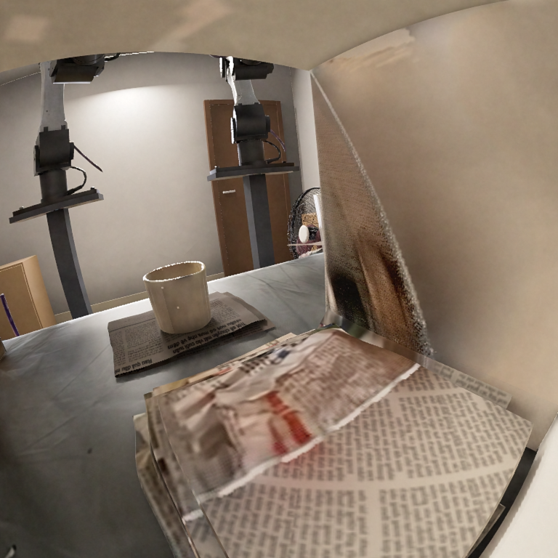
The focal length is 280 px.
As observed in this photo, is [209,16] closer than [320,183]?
Yes

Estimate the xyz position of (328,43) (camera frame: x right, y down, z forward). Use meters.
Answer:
(0.036, -0.170, 0.153)

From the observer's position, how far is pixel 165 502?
11.2cm

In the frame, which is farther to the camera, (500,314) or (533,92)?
(500,314)

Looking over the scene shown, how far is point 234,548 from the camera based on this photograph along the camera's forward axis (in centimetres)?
6.9

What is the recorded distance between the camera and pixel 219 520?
0.081m

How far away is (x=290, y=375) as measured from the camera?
0.569 feet

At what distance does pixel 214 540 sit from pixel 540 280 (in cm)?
19.0

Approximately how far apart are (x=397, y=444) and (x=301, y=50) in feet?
0.852

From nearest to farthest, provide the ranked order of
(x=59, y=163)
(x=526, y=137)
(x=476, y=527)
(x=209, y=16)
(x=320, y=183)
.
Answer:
(x=476, y=527) < (x=526, y=137) < (x=209, y=16) < (x=320, y=183) < (x=59, y=163)

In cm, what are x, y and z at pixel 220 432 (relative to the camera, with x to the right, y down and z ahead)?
(-3.1, 8.0, 13.0)

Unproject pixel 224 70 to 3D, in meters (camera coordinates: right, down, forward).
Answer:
(-0.153, -0.580, 0.628)

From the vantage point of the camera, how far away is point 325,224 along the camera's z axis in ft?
0.794

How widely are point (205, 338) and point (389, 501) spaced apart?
239 mm

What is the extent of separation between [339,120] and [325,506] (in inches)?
9.59

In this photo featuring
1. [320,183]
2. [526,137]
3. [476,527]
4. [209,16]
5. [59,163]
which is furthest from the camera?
[59,163]

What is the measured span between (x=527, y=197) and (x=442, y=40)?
0.105 metres

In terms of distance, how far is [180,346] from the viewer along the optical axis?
0.271 m

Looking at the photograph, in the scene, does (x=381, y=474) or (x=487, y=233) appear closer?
(x=381, y=474)

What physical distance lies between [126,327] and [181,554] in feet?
0.978

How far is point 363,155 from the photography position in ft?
0.611

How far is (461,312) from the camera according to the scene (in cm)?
14.6

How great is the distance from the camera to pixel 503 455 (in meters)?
0.083
